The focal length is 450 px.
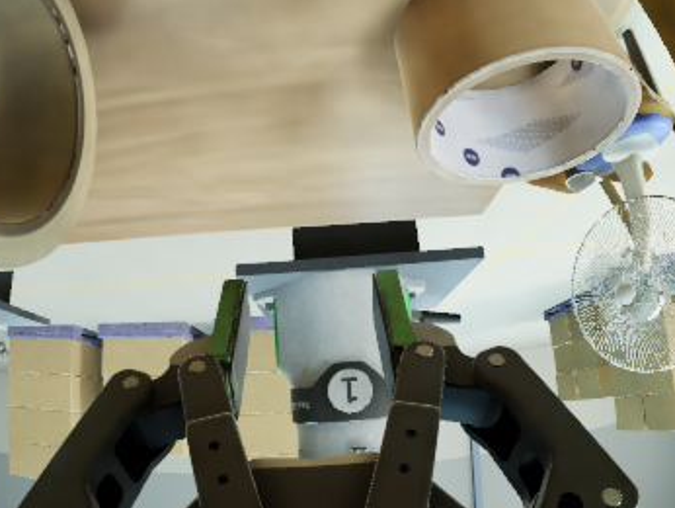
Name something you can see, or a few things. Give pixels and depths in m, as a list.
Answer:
- electric fan (627, 155): 0.859 m

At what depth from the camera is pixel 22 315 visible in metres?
0.552

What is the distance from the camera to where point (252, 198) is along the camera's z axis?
0.290m

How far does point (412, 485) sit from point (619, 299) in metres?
0.906

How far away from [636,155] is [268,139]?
0.965 meters

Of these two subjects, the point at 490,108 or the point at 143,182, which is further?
the point at 143,182

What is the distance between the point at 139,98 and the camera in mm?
181

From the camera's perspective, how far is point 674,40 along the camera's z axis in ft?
2.397

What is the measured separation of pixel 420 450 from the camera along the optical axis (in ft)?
0.285

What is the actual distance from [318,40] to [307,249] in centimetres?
32.6

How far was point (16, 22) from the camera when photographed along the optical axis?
11.1 centimetres

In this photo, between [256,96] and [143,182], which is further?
[143,182]

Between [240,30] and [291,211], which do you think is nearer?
[240,30]

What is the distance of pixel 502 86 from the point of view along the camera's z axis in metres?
0.195

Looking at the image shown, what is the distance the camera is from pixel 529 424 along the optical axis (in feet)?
0.310

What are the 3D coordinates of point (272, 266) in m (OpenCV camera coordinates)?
(-0.061, 0.012, 0.418)

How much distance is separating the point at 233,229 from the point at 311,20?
21.0 centimetres

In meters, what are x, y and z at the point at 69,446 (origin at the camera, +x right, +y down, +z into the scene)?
(-0.064, 0.047, 0.089)
